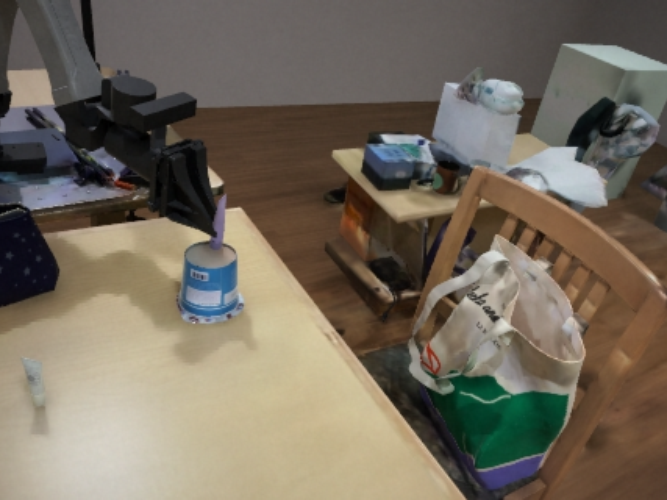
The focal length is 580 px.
The white tube seen at (33, 367) sits 63.9 cm from the camera.
The real-world distance between the canvas tote bag seen at (513, 378) and the white paper bag seen at (474, 128) is approximately 143.9 cm.
The distance between the camera and the canvas tote bag seen at (513, 378) comes out to 93.9 cm.
Point (160, 136) is at a depth of 79.4 cm.
The Euclidean distance from point (107, 330) to the white tube seen at (33, 367) measures 14.9 cm.
The nearer to the camera, of the blue cup seen at (219, 303) and the white paper bag seen at (474, 128), is the blue cup.
